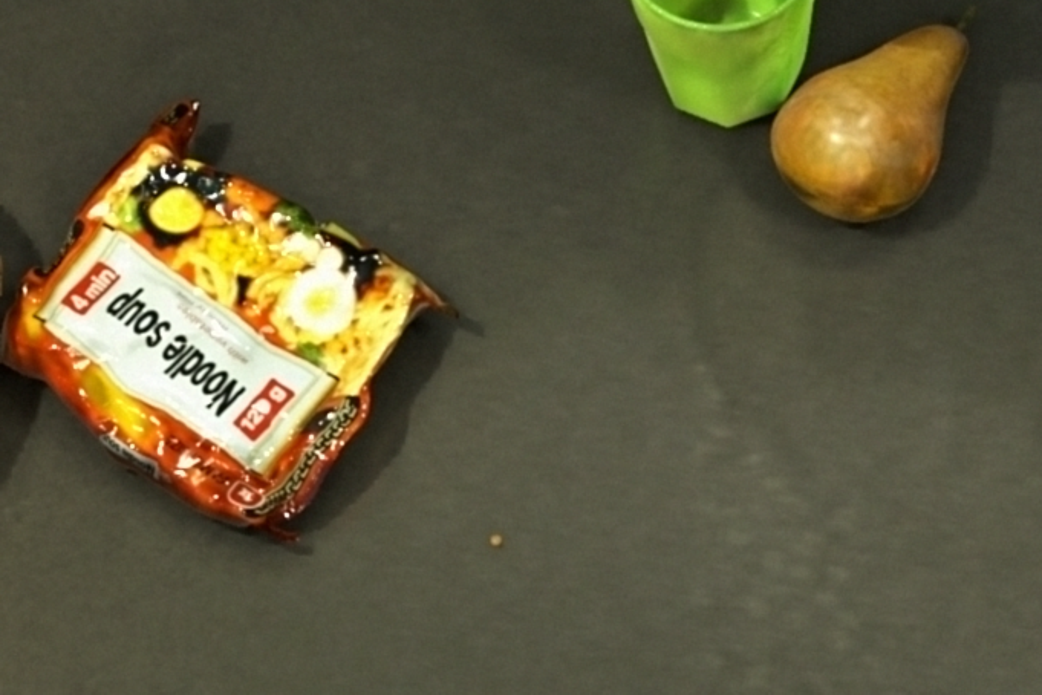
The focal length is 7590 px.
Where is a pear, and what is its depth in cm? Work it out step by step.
Position in the image: (860, 135)
Edges: (862, 56), (924, 190)
Size in pixels = √((924 - 862)² + (190 - 56)²) = 148 px
Physical size ≈ 6.3 cm
Depth = focal length · physical size / size in pixels = 7590 · 6.3 / 148 = 323.1 cm
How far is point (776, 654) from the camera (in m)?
3.16
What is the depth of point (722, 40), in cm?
319.0
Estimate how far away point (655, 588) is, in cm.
317.4
